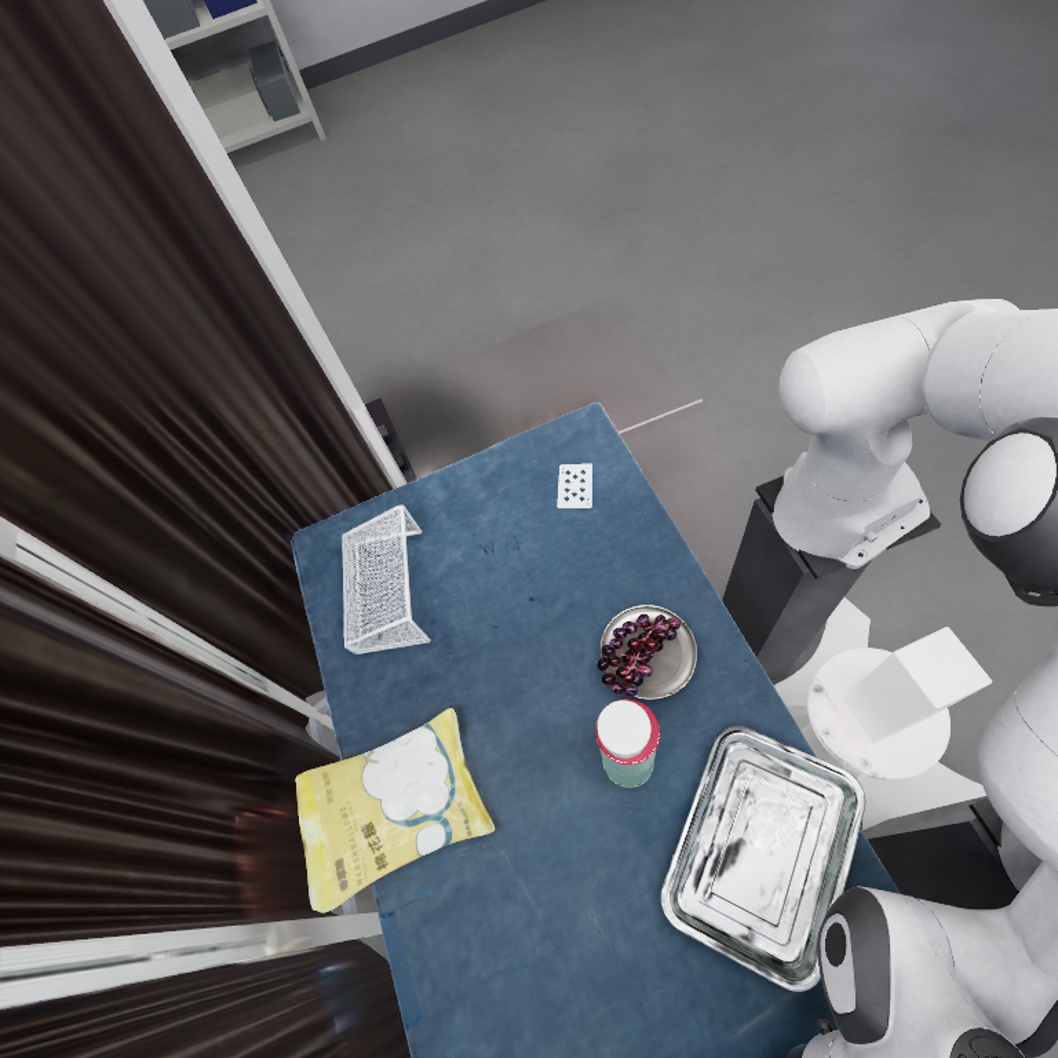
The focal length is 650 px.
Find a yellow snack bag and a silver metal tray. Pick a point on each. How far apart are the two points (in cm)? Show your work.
Yellow snack bag: at (343, 823), depth: about 85.0 cm
Silver metal tray: at (787, 801), depth: about 82.5 cm
Difference across the image: about 56.9 cm
Depth difference = 85.0 - 82.5 = 2.5 cm
Total distance = sqrt(difference across the image^2 + depth difference^2) = sqrt(56.9^2 + 2.5^2) = 57.0 cm
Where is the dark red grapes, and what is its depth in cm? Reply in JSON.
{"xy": [628, 675], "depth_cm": 89.1}
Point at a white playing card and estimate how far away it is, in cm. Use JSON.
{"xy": [572, 478], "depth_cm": 109.4}
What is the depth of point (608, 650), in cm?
91.9
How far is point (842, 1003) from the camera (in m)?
0.51
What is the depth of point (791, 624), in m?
1.20
